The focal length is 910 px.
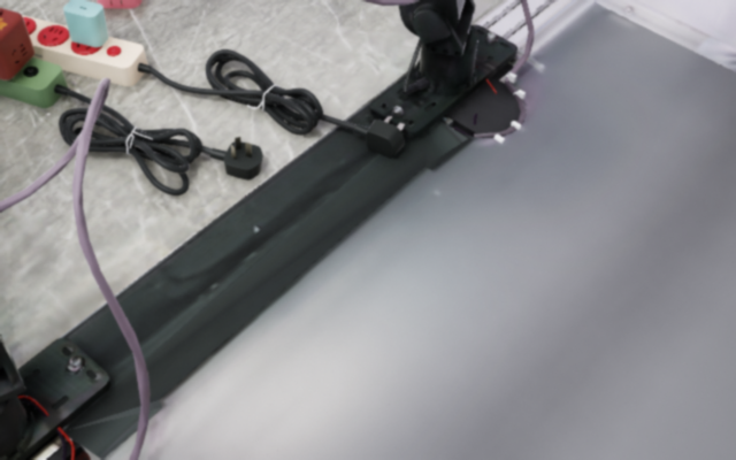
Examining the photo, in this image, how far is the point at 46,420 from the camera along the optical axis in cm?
76.5

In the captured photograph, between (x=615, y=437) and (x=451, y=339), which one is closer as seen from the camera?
(x=615, y=437)

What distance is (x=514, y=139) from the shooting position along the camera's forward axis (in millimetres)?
1008

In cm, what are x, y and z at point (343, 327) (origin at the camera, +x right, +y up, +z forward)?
(-2.3, -9.1, 84.6)

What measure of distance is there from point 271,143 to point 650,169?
41.4cm

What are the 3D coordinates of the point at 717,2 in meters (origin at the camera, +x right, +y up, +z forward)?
(0.429, 0.279, 1.113)

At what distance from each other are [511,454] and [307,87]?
0.502m

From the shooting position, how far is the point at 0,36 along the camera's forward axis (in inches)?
38.43

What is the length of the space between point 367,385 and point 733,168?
0.482 metres

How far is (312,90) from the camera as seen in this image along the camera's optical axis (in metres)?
1.061

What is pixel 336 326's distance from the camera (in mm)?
847

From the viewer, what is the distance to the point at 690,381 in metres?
0.816

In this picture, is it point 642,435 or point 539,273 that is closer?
point 642,435

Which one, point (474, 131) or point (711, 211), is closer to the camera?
point (711, 211)

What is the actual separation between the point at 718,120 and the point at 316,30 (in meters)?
0.489

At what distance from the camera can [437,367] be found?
82.0 cm

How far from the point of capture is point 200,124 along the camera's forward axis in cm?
102.2
